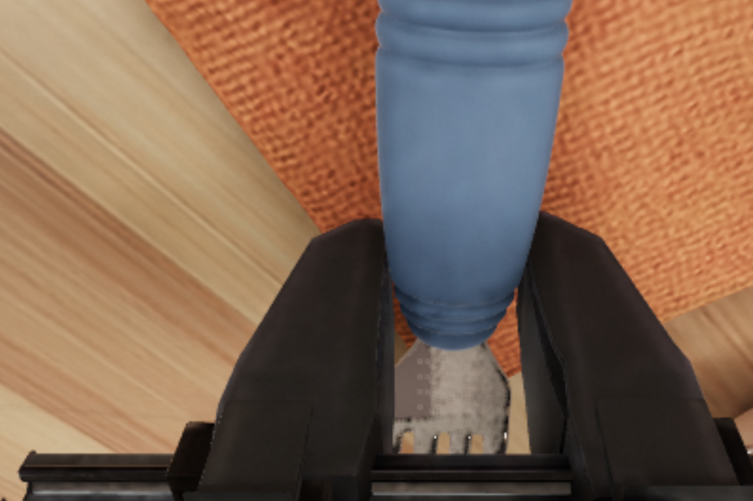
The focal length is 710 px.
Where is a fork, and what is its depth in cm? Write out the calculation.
Pixel: (465, 40)
Opposite edges: (375, 76), (561, 87)
Apparent span = √((561 - 375)² + (87 - 76)²) = 186 px
Actual span ≈ 2.2 cm
Depth = focal length · actual span / apparent span = 710 · 2.2 / 186 = 8.4 cm
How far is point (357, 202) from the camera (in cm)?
12.5
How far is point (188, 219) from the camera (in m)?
0.134
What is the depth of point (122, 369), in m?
0.157
